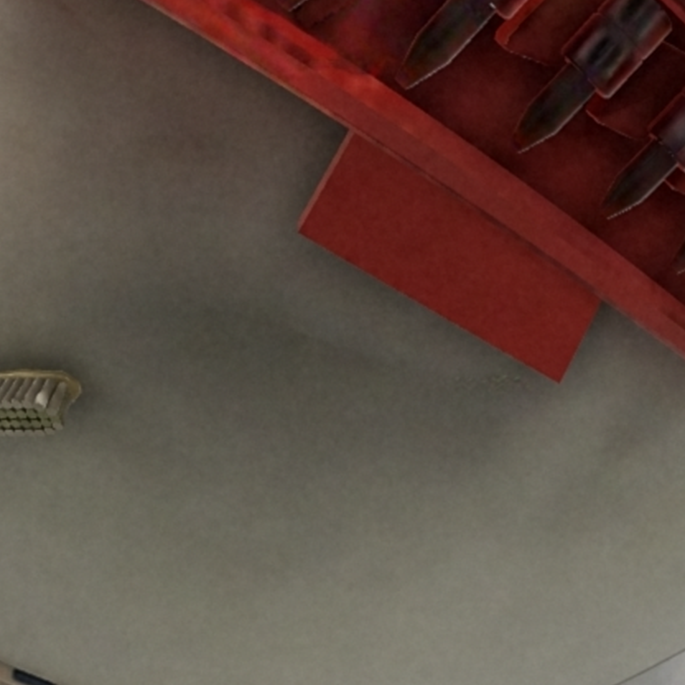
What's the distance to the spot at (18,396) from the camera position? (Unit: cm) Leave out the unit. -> 15.0
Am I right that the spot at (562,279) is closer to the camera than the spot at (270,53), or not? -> Nope
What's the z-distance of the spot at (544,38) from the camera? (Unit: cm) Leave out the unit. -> 10.7
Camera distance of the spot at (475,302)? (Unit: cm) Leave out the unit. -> 13.5
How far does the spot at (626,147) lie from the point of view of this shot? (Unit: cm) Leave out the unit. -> 12.7
